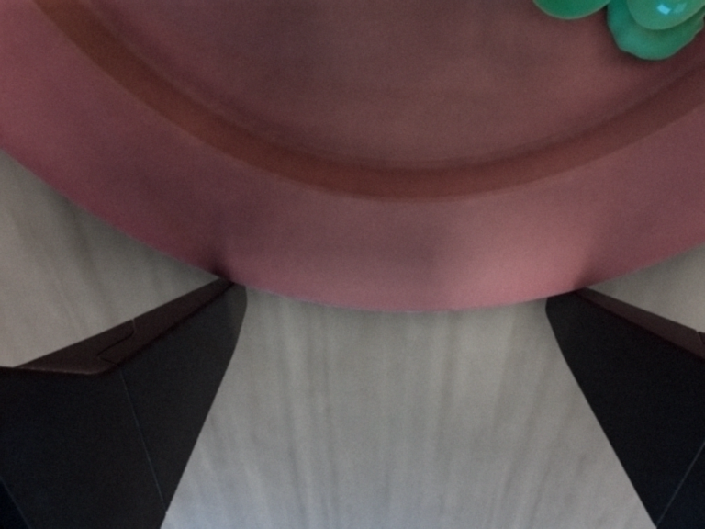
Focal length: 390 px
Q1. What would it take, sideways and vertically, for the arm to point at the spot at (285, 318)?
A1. 3 centimeters to the left / 1 centimeter down.

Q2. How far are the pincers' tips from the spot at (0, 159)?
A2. 11 centimeters.

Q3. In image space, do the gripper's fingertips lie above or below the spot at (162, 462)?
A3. The gripper's fingertips appear above the spot at (162, 462) in the camera image.

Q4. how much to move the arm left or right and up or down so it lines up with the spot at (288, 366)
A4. 3 centimeters to the left / 3 centimeters down.

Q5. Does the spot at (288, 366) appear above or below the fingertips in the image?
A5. The spot at (288, 366) appears below the fingertips in the image.

